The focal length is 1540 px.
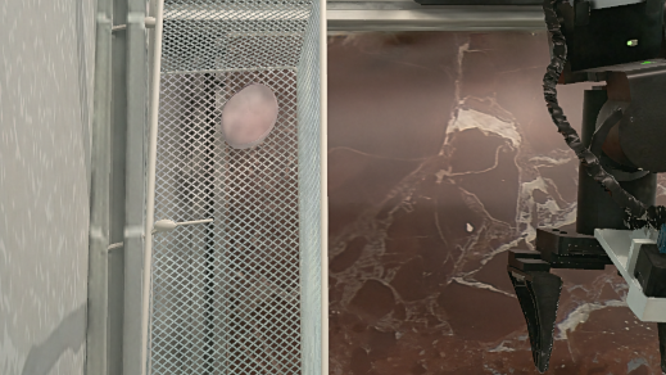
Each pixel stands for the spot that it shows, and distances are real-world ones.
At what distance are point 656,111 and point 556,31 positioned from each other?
0.095m

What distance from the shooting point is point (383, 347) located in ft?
4.067

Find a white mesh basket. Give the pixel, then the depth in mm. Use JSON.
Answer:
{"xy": [316, 208], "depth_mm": 934}

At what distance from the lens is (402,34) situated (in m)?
1.333

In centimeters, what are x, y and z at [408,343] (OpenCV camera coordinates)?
(6.1, 12.5, 124.1)

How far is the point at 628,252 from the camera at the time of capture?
1065 millimetres

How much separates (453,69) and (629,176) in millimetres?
290

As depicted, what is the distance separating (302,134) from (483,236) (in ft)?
0.887

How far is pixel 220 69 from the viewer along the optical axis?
1104mm

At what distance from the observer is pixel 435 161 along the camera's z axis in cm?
129.4

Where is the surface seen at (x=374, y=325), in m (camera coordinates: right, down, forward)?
(0.033, 0.111, 1.246)

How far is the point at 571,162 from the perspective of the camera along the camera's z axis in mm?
1296

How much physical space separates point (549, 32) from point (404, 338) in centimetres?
30.3

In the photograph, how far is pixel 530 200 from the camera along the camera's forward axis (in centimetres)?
128.4

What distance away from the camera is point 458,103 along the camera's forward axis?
1.313m
